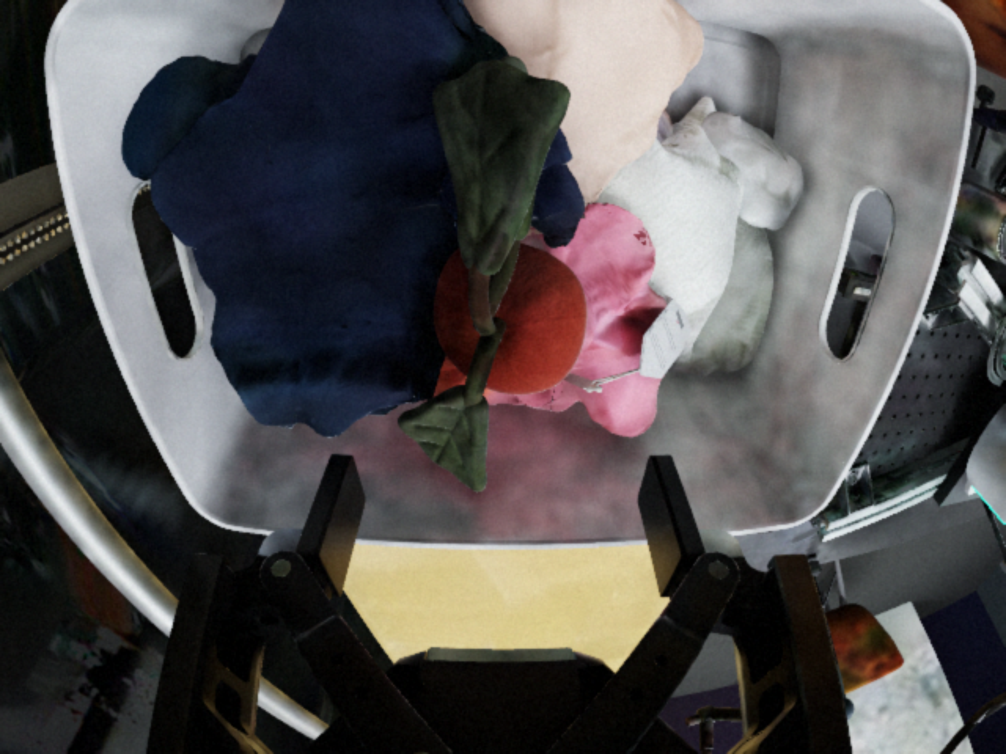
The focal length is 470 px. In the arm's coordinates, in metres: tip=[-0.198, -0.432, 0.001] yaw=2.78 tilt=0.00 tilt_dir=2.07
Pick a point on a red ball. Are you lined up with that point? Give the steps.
Red ball: at (494, 302)
Where the gripper would land: (501, 342)
Error right in the picture ≈ -0.003 m
Error up in the picture ≈ 0.019 m
Picture right, in the arm's axes = (cos(yaw), sin(yaw)) = (cos(2.78), sin(2.78)) = (-0.935, 0.354)
Picture up, in the arm's axes = (-sin(yaw), cos(yaw)) = (-0.354, -0.935)
Move = error right * picture right + error up * picture up = -0.003 * (-0.935, 0.354) + 0.019 * (-0.354, -0.935) = (-0.004, -0.019) m
Target = tip + move = (-0.198, -0.432) + (-0.004, -0.019) = (-0.202, -0.451) m
Distance to move = sqrt((-0.004)^2 + (-0.019)^2) = 0.019 m
Lined up (within 0.02 m)? 0.019 < 0.02, so yes
